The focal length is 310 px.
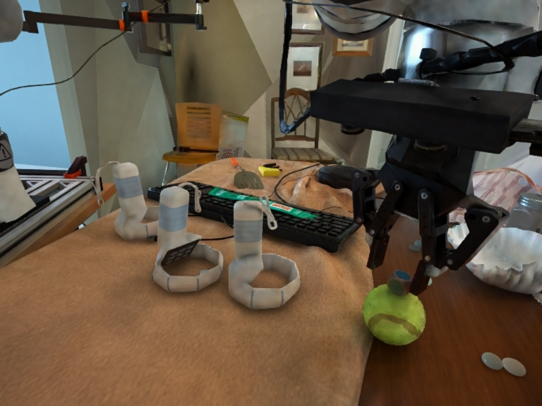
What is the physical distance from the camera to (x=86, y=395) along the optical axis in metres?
0.265

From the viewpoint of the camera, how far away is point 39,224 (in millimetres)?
584

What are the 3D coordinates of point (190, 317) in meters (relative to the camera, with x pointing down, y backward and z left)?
(0.132, -0.359, 0.092)

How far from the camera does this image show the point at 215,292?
15.65 inches

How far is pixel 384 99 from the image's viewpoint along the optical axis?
0.195 m

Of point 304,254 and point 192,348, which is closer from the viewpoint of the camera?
point 192,348

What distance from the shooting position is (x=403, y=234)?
0.598m

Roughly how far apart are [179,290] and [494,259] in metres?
0.506

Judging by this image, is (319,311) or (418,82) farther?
(319,311)

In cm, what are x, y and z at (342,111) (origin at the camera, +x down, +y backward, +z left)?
(-6.5, -22.3, -5.1)

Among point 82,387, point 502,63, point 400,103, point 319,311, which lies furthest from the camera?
point 319,311

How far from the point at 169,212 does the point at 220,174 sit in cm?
50.0

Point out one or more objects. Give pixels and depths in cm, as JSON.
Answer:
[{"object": "green packaging", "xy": [301, 213], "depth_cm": 57.5}, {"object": "white controller", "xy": [243, 269], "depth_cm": 38.1}, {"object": "colour die", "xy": [401, 281], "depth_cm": 31.5}, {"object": "tennis ball", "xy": [389, 327], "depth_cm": 31.6}]

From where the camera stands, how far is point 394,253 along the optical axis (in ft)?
1.736

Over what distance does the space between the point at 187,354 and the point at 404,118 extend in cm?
28.9

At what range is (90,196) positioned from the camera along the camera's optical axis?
2.521 feet

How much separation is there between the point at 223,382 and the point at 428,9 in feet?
1.121

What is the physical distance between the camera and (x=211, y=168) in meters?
0.937
